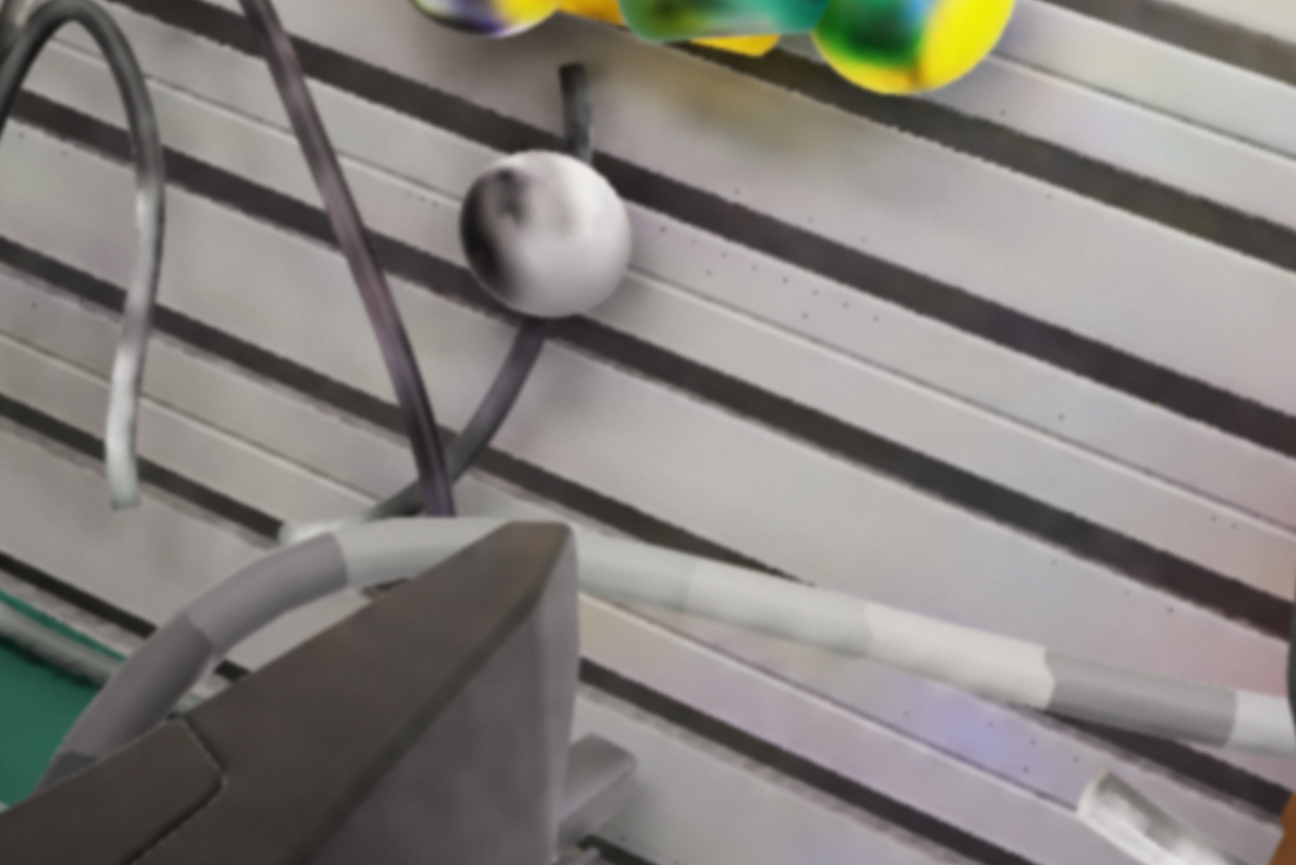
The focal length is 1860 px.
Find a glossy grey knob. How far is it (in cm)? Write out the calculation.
Position in the image: (518, 209)
Edge pixels: (459, 234), (631, 234)
Span in the image = 631 - 459 = 172 px
Actual span: about 3.0 cm
Depth = focal length * actual span / span in the image = 1860 * 3.0 / 172 = 32.4 cm
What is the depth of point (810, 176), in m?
0.34
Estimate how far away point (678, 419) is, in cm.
34.4
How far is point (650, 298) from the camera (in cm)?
34.5
